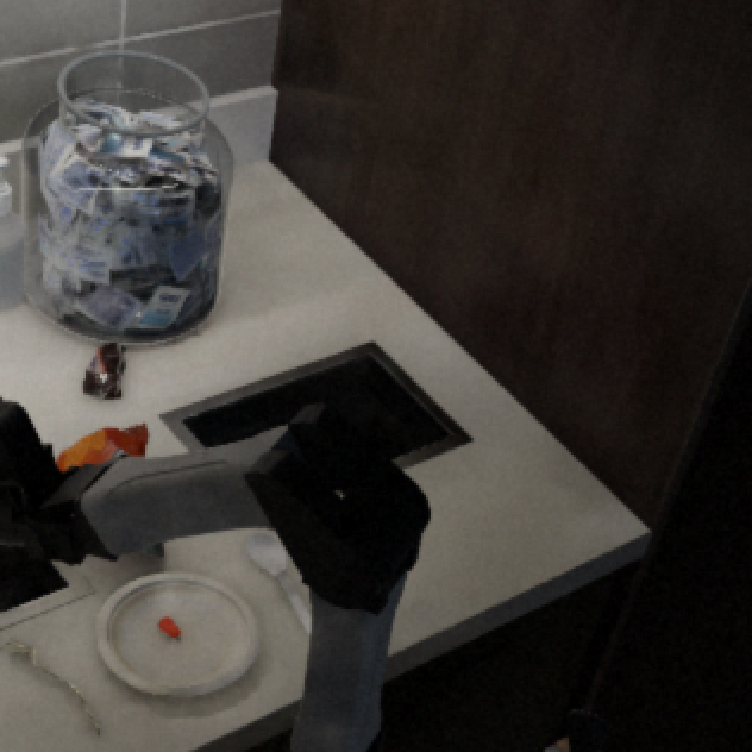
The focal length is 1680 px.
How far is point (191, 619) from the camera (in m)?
1.597
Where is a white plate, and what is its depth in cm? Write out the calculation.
Position in the image: (201, 605)
Edges: (95, 634), (258, 634)
Size in the image = 258 - 95 = 163 px
Actual size ~ 14.8 cm
Distance from the camera = focal length * actual size / size in the image = 1680 * 14.8 / 163 = 152.5 cm
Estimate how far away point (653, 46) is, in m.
1.582
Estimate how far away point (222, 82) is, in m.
2.030
